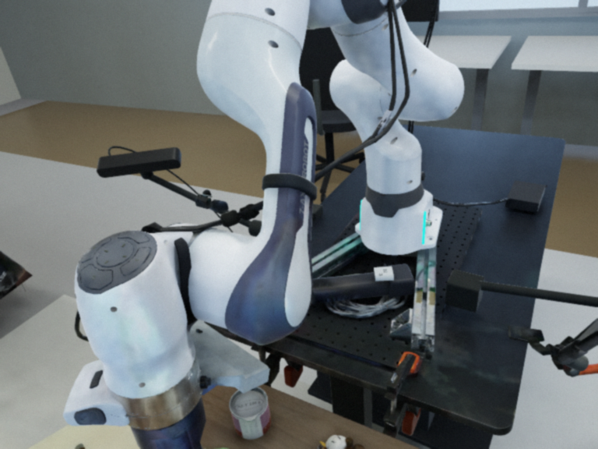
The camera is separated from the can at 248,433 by 78.5 centimetres.
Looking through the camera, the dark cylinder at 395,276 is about 94.1 centimetres away.
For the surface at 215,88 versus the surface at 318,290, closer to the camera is the surface at 215,88.
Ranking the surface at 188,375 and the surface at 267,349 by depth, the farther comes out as the surface at 267,349.
